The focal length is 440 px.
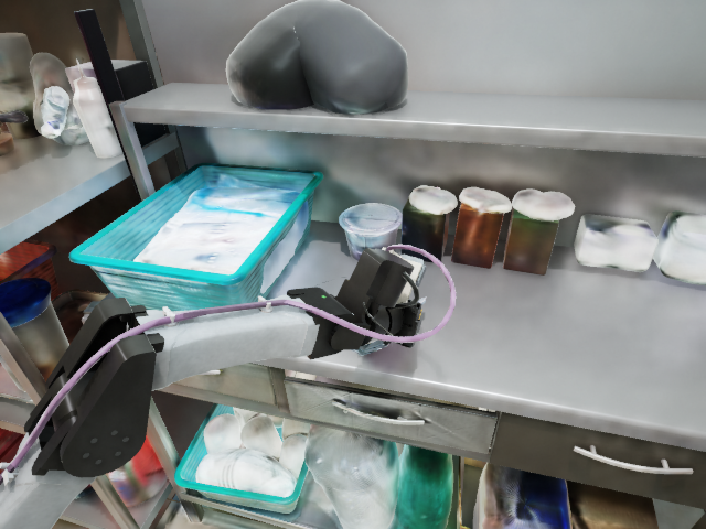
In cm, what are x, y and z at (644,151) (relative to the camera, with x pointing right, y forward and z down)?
(44.7, 67.1, -17.3)

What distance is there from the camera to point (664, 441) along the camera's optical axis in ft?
2.088

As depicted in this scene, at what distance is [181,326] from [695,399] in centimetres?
73.8

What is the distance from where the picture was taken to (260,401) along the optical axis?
866 mm

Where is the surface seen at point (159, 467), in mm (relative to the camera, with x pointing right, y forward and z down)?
(-534, 1207, 561)

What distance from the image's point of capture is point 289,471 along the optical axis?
119.0cm

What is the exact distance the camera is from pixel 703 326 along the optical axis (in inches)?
30.96

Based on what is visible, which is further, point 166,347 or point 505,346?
point 505,346

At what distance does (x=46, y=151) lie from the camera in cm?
99.2

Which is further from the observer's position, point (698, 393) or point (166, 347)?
point (698, 393)

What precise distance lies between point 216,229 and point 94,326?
1.804 ft

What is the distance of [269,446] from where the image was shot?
47.35 inches

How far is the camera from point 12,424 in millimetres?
928

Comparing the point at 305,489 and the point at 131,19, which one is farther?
the point at 305,489

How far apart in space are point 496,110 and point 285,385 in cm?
61.4

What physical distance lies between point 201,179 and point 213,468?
29.85 inches

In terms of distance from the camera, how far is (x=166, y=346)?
0.375 metres
